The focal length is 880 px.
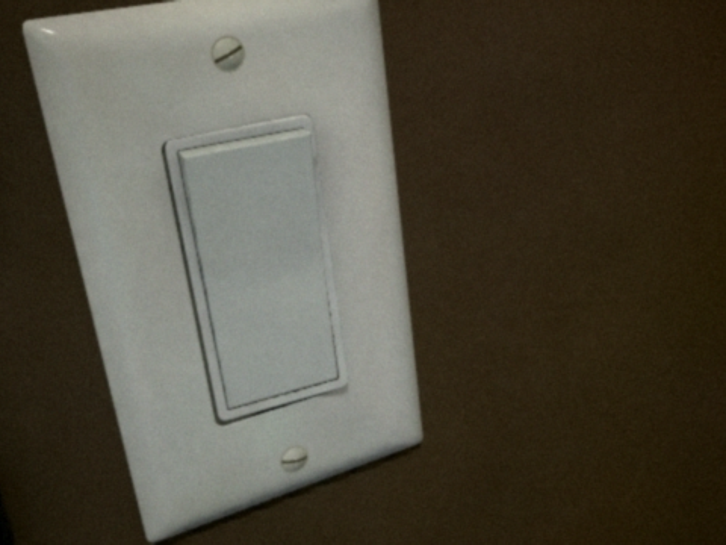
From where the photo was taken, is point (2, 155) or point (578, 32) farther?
point (578, 32)

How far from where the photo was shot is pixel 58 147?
0.173 m

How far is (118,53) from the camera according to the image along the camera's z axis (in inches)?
6.69

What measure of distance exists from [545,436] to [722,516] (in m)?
0.095

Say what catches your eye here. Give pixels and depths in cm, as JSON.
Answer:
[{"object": "light switch", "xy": [229, 200], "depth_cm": 18.3}]

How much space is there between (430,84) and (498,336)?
0.237 ft

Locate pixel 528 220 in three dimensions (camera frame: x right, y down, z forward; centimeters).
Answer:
(4.4, -1.4, 23.2)

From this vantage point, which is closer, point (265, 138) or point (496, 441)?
point (265, 138)

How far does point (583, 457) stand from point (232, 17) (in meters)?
0.168

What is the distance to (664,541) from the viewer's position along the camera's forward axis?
0.295m

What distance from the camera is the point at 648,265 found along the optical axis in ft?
0.840

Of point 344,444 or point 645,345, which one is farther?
point 645,345

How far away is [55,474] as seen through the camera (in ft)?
0.635

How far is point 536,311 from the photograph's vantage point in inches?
9.51

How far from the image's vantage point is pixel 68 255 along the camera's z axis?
0.596 feet

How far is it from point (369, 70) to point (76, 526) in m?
0.121

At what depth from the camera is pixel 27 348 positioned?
183 millimetres

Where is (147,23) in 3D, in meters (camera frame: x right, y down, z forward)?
(-0.042, -0.048, 0.172)
